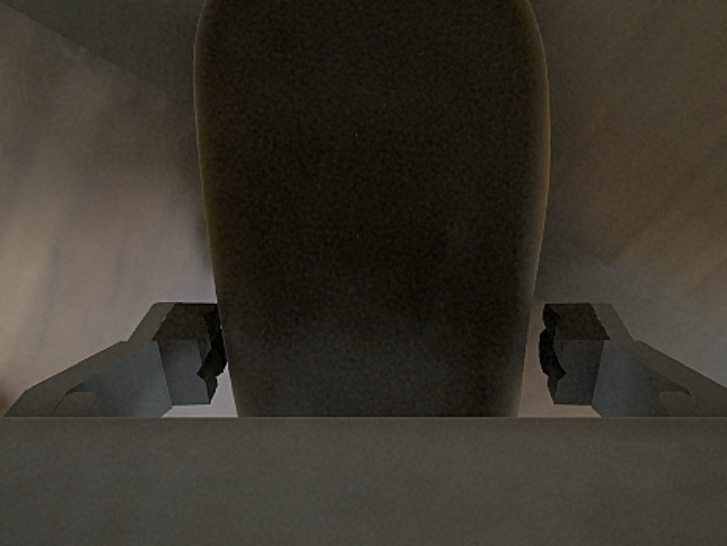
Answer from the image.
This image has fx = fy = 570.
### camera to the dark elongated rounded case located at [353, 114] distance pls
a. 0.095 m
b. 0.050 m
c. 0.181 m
a.

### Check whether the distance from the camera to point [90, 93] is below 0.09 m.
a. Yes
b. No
b.

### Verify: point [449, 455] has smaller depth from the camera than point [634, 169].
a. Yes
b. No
a.

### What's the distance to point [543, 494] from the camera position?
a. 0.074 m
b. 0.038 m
a.

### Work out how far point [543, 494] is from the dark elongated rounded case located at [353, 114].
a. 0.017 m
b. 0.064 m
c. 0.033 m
b.

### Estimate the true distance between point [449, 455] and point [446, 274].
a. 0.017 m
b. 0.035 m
b.

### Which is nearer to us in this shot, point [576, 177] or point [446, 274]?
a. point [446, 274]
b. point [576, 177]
a.

